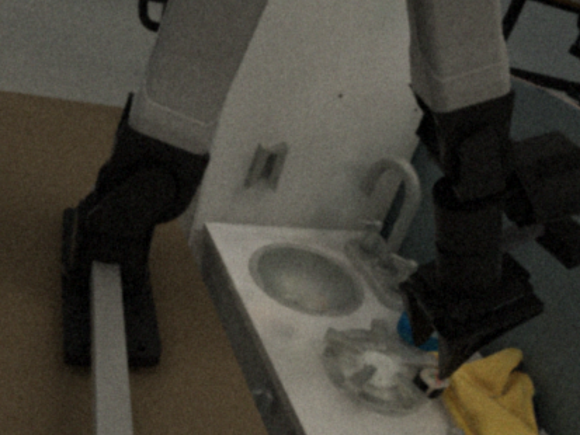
Input: Report the depth value at the sink bowl at (330, 292).
Output: 86 centimeters
Input: How much distance separates the camera from the spout at (400, 162)?
Output: 82 centimeters
Input: Work out how far the yellow cloth at (479, 397) is from the camera's viewpoint.
Output: 64 centimeters
Input: Nearer to camera: the point at (162, 432), or the point at (308, 268)?
Output: the point at (162, 432)
Input: Give me the range from the camera to the point at (496, 218).
Output: 50 centimeters
Input: Which is more close to camera, the point at (468, 192) or the point at (56, 418)?
Output: the point at (56, 418)
